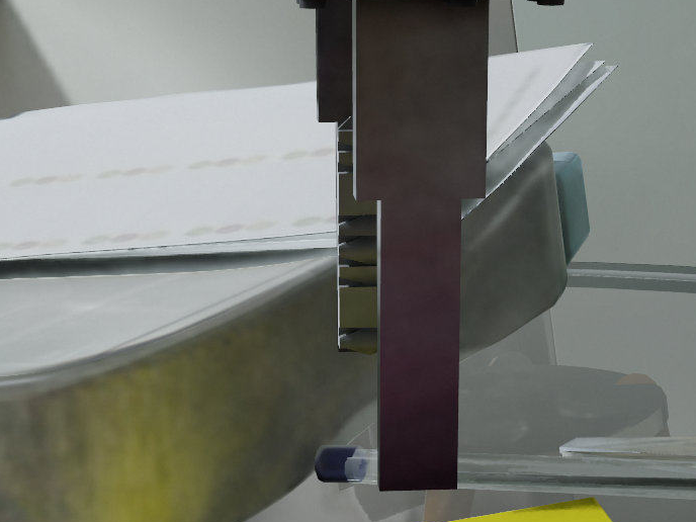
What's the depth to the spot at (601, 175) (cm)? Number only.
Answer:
219
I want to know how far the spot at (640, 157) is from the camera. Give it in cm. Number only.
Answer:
217
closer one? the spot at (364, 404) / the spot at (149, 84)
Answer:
spot at (364, 404)
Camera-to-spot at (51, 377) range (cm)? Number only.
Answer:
36
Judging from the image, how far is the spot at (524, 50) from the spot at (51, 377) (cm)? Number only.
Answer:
184
